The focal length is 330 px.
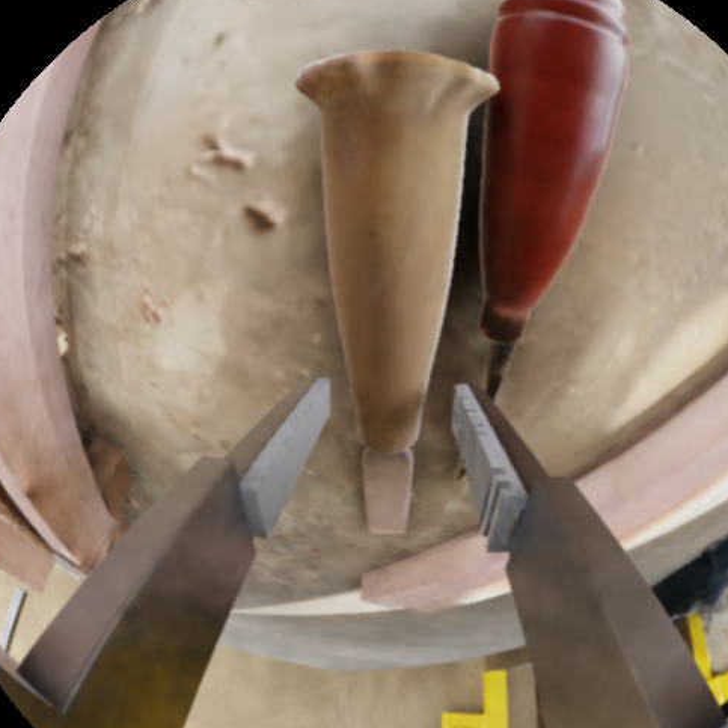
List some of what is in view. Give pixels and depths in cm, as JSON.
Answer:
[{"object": "black cloth", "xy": [715, 562], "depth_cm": 20.6}, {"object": "chisel", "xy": [388, 342], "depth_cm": 8.2}]

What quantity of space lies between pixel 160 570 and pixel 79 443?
16.6 cm

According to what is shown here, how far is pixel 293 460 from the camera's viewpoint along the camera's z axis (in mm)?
63

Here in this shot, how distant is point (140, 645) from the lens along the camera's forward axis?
18 mm

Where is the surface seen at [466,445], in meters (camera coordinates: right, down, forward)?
(0.024, 0.019, 0.072)

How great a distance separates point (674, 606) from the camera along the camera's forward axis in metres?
0.241

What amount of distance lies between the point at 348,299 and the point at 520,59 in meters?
0.068

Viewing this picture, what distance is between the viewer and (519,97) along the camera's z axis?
0.158 ft

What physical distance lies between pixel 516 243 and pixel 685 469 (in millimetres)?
135

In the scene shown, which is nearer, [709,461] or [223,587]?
[223,587]

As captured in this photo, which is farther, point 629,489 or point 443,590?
point 443,590

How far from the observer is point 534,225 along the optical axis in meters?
0.064

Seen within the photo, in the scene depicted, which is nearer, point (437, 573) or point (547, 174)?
point (547, 174)

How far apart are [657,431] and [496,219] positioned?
0.139 m

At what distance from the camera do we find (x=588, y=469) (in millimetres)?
142

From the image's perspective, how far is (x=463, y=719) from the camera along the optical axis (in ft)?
1.903

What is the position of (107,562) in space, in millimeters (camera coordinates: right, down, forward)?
(-27, 19, 23)

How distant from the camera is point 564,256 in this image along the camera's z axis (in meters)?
0.070
